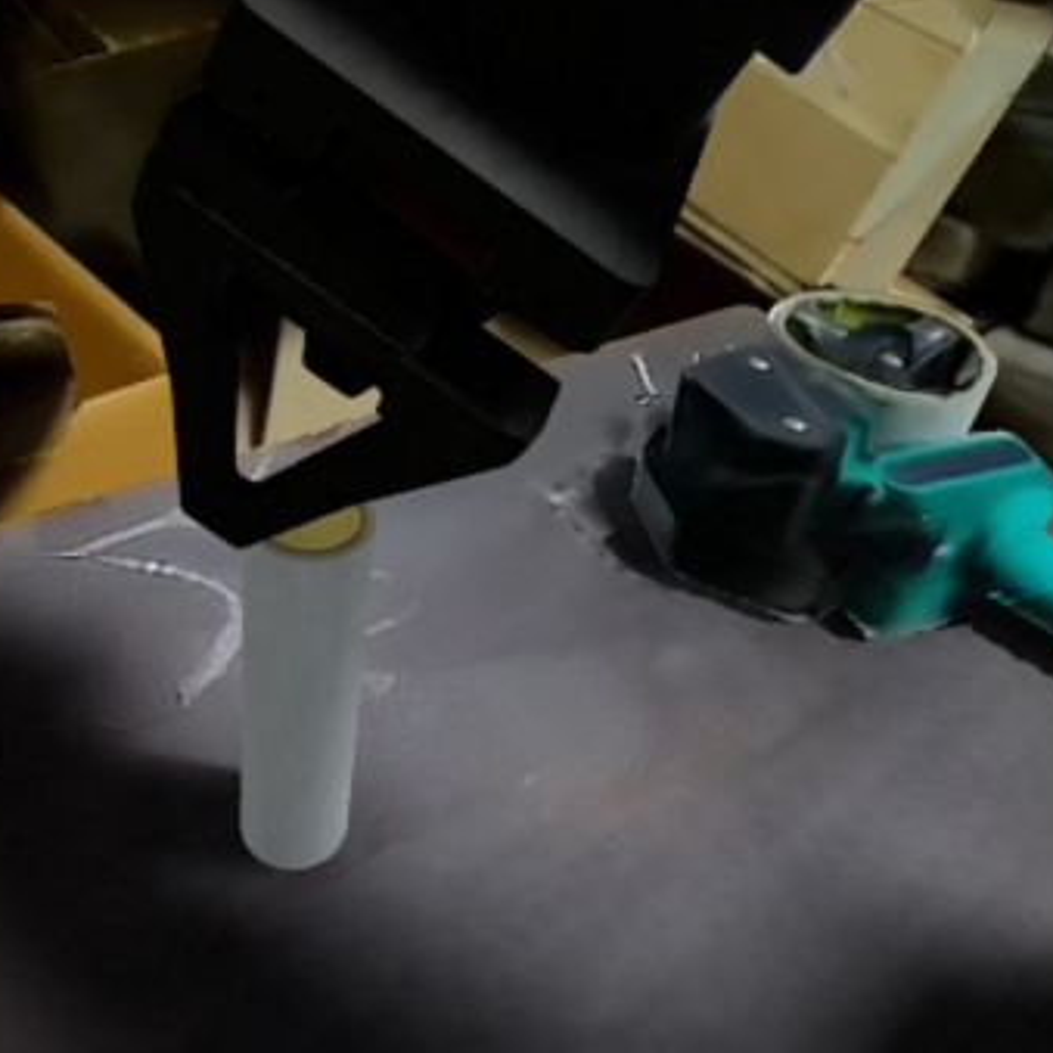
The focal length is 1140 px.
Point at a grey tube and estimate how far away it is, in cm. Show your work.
Position in the image: (302, 799)
Edge pixels: (243, 686), (360, 686)
Span in pixels = 360 - 243 = 117 px
Real span ≈ 2.8 cm
Depth = focal length · real span / span in pixels = 1140 · 2.8 / 117 = 27.3 cm
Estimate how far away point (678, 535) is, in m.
0.41
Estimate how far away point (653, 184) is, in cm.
17.0
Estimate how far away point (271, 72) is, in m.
0.14
